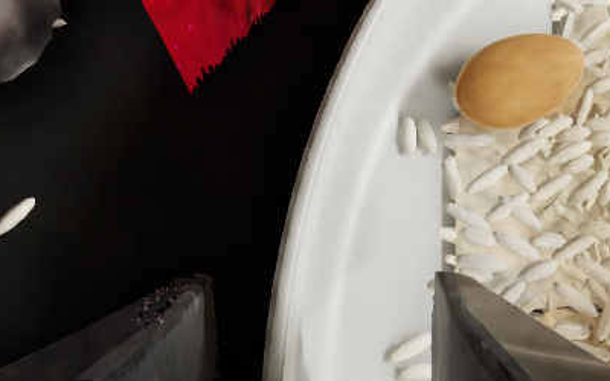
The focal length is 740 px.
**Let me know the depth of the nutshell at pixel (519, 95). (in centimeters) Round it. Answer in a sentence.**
I'd say 10 cm.

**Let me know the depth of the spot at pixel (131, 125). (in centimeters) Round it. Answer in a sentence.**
I'd say 9 cm.

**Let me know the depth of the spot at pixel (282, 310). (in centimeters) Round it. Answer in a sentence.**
I'd say 7 cm.

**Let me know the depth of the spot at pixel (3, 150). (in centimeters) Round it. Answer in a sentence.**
I'd say 9 cm.

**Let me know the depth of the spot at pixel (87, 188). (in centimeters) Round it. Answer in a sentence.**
I'd say 9 cm.

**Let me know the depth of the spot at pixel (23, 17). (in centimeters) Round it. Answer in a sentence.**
I'd say 8 cm.

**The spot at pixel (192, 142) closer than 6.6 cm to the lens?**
no

